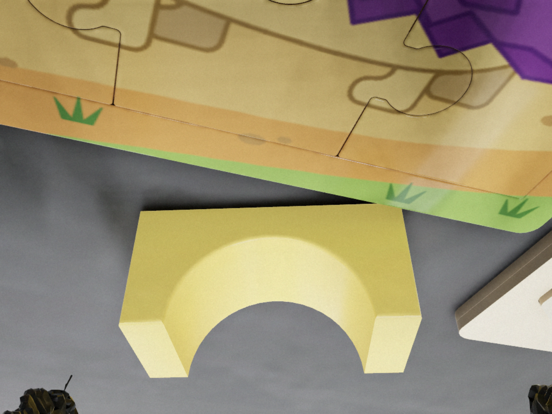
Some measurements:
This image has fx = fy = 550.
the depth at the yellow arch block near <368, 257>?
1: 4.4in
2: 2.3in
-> 1
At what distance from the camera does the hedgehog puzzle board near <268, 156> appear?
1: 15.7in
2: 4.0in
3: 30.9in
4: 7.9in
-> 2
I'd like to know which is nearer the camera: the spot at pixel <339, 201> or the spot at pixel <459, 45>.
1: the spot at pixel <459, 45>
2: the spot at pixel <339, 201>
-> 1
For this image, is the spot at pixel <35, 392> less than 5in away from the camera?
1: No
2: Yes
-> 2
